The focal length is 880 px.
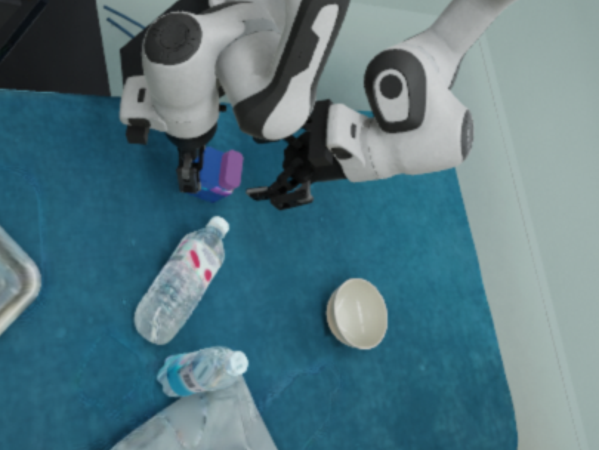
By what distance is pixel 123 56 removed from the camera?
5.810ft

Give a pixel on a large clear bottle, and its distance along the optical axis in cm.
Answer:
[207, 250], 128.5 cm

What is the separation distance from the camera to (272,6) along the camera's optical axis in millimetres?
1443

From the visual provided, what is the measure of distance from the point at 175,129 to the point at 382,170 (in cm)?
29.1

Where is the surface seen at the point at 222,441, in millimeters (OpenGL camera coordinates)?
(-111, -311, -1266)

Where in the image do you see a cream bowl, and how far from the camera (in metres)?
(358, 305), 1.517 metres

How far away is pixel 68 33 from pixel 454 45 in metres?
1.099

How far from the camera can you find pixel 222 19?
1.043m

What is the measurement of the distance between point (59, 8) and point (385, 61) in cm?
112.4

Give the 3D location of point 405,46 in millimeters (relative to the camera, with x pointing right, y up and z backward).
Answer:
(142, 238, -1169)

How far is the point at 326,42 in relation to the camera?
973 mm

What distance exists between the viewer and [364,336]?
1.497 metres

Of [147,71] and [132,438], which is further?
[132,438]

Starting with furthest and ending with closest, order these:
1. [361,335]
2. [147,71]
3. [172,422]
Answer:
[361,335] → [172,422] → [147,71]

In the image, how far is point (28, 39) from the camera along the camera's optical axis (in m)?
1.937

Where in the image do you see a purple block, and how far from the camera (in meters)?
(229, 172), 1.330 meters

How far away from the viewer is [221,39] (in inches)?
40.75

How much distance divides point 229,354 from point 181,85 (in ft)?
1.162

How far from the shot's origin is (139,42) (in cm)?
172.0

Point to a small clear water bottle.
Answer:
(188, 376)
